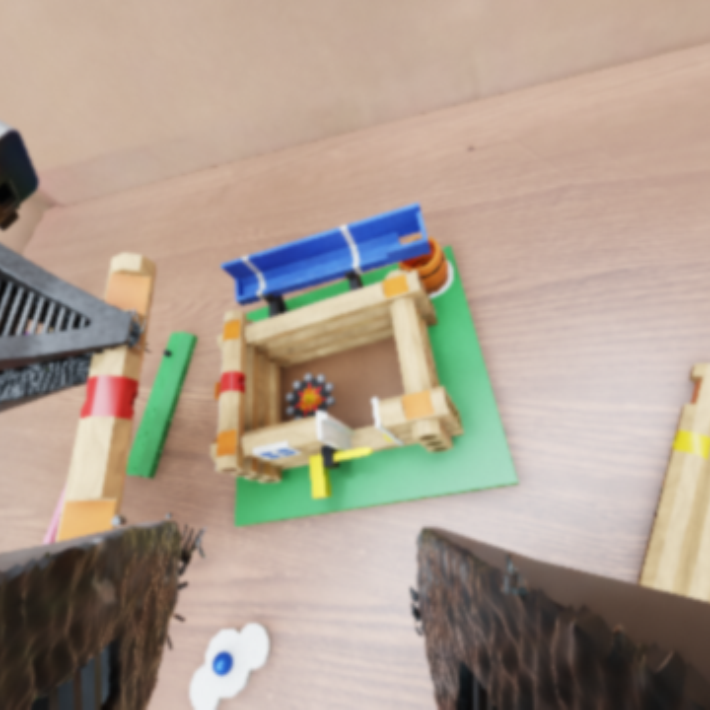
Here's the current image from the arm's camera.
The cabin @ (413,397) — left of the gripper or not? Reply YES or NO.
NO
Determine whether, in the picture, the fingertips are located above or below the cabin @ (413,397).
Below
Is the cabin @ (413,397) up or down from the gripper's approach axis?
Down
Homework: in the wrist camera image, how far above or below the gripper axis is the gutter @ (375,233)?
Up: 4.6 in
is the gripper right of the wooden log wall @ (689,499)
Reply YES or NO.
NO
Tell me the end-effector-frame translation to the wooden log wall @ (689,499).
Right: 8.8 in / down: 2.6 in / forward: 6.7 in
